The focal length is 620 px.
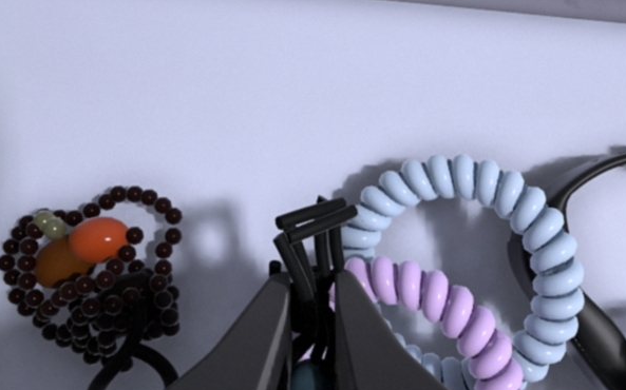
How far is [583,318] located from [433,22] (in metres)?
0.075

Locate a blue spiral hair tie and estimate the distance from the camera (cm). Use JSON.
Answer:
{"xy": [460, 179], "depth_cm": 12.4}

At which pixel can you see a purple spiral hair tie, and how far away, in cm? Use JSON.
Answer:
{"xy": [499, 369], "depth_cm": 11.4}

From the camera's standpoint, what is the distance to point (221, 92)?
14.7 cm

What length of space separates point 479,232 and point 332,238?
0.052 meters

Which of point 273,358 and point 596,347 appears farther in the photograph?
point 596,347

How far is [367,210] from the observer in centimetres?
13.2

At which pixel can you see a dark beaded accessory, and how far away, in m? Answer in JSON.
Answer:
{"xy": [147, 307], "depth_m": 0.134}

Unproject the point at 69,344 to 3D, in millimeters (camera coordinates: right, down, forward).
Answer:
(-54, 33, 141)

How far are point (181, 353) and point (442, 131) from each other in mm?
80

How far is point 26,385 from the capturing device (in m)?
0.146

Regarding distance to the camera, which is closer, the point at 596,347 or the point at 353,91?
the point at 596,347

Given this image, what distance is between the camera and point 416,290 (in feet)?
0.387

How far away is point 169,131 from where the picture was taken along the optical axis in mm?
147

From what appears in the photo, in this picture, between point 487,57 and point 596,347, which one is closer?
point 596,347

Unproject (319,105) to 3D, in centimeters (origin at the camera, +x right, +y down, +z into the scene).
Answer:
(0.2, -2.1, 14.6)

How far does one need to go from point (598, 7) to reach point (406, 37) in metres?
0.044

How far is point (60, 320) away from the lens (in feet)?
0.479

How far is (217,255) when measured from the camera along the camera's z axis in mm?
146

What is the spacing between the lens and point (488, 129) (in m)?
0.145
